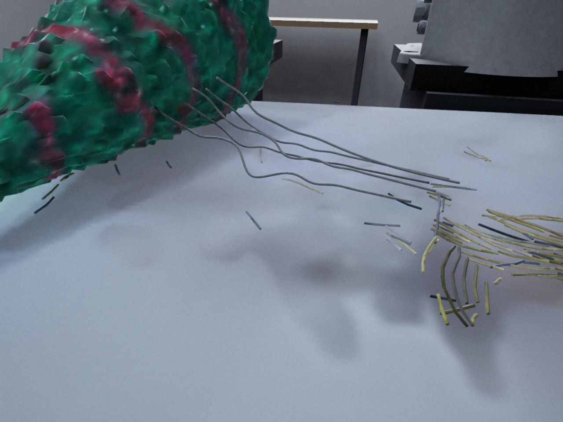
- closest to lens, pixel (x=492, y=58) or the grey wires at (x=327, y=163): The grey wires at (x=327, y=163).
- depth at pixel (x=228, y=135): 16 cm.
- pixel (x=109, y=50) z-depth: 12 cm.
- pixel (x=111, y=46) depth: 12 cm.
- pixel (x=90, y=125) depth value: 11 cm.
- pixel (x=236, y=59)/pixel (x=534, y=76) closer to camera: Pixel (x=236, y=59).
